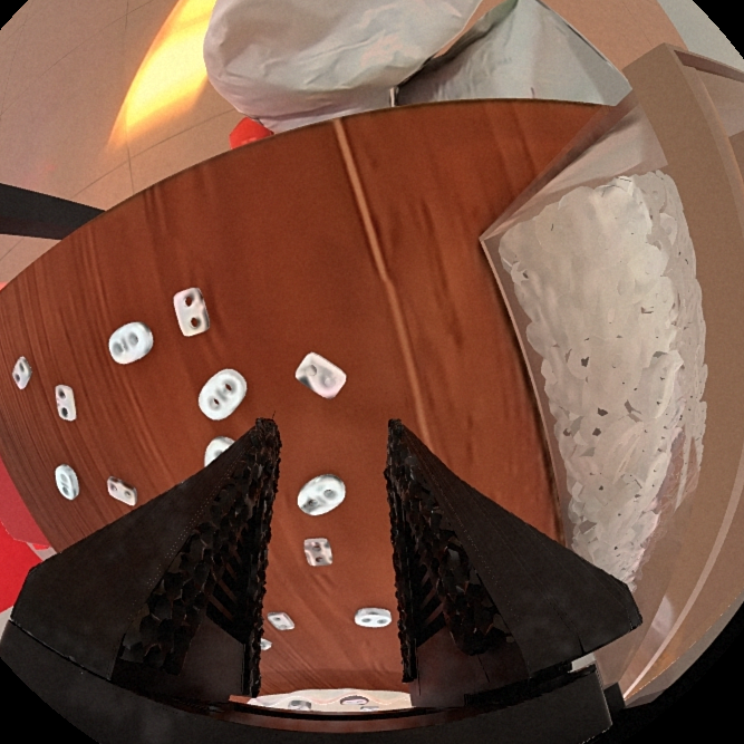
Q: What's the actual width across the loose white component at (327, 380)?
A. 0.7 inches
B. 2.8 inches
C. 5.6 inches
D. 1.4 inches
A: A
